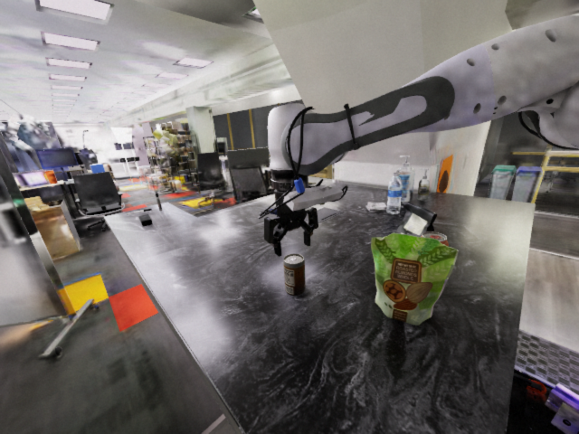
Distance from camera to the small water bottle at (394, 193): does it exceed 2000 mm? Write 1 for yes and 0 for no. 0
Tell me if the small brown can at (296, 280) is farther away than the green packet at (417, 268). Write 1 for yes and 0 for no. 1
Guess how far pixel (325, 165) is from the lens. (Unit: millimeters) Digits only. 390
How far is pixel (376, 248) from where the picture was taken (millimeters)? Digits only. 542
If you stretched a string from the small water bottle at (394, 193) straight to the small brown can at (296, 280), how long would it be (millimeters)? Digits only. 786
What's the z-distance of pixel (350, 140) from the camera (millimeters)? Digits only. 359
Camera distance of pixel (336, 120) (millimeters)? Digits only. 357
